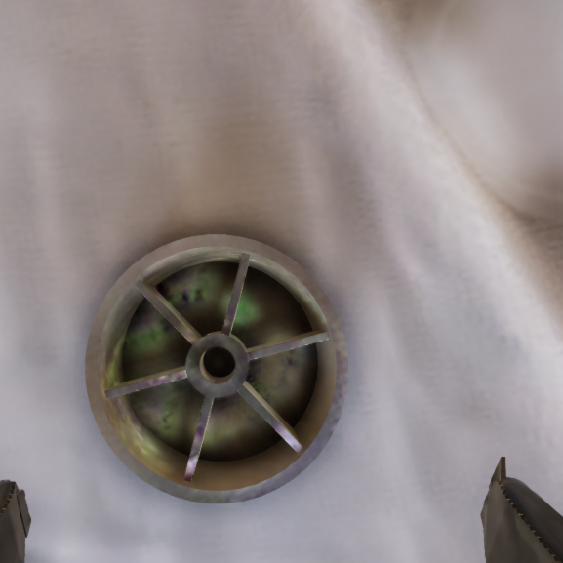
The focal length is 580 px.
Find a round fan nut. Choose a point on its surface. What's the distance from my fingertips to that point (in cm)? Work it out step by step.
Where the fingertips would meet: pixel (257, 503), depth: about 10.0 cm
Round fan nut: pixel (193, 397), depth: about 13.0 cm
Forward = object depth - fingertip depth = 13.0 - 10.0 = 3.0 cm
Right of the fingertips: about -1.4 cm
Down from the fingertips: about -1.1 cm
Total distance = sqrt(forward^2 + right^2 + down^2) = sqrt(3.0^2 + (-1.4)^2 + (-1.1)^2) = 3.5 cm
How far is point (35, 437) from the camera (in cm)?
13.1
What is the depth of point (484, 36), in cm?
14.2
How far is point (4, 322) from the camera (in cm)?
13.4
